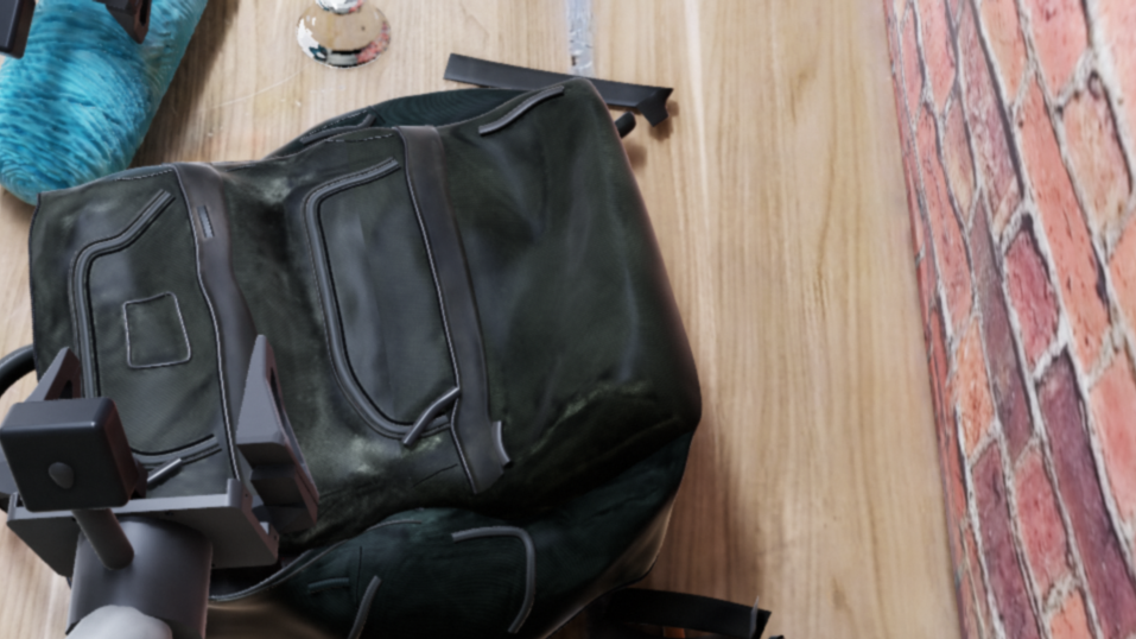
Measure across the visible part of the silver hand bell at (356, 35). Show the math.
True span ≈ 7.7 cm
Edge pixels: (295, 35), (391, 35)
Apparent span = 391 − 295 = 96 px
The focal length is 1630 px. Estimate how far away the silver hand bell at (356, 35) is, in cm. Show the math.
Distance from the camera = focal length × true span ÷ apparent span = 1630 × 7.7 ÷ 96 = 130.7 cm
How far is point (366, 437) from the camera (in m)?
1.033
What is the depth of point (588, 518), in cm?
103.6
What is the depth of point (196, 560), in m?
0.714
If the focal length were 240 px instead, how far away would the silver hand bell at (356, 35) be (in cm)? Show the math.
Distance from the camera = focal length × true span ÷ apparent span = 240 × 7.7 ÷ 96 = 19.2 cm
